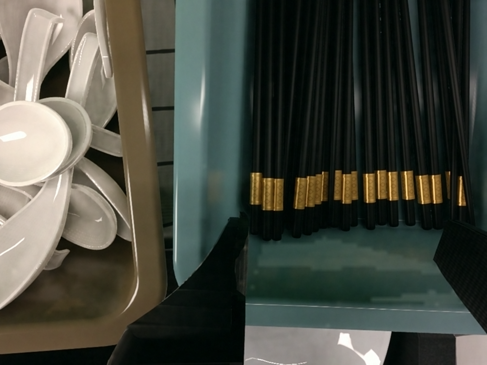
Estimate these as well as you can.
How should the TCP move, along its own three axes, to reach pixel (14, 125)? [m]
It's 0.154 metres left, 0.033 metres up and 0.049 metres forward in the gripper's frame.
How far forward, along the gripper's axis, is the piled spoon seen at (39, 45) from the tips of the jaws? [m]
0.078 metres forward.
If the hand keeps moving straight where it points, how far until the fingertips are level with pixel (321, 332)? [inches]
Approx. 2.0 inches.
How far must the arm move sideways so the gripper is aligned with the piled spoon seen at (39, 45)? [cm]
Something like 14.8 centimetres left.
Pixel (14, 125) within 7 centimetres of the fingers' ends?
No.
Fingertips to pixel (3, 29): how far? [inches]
About 8.1 inches.
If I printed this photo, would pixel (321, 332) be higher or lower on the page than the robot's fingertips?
Pixel (321, 332) is lower in the photo.
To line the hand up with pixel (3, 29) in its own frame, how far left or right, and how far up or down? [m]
To line the gripper up with pixel (3, 29) in its own frame, it should move 0.171 metres left and 0.077 metres up.
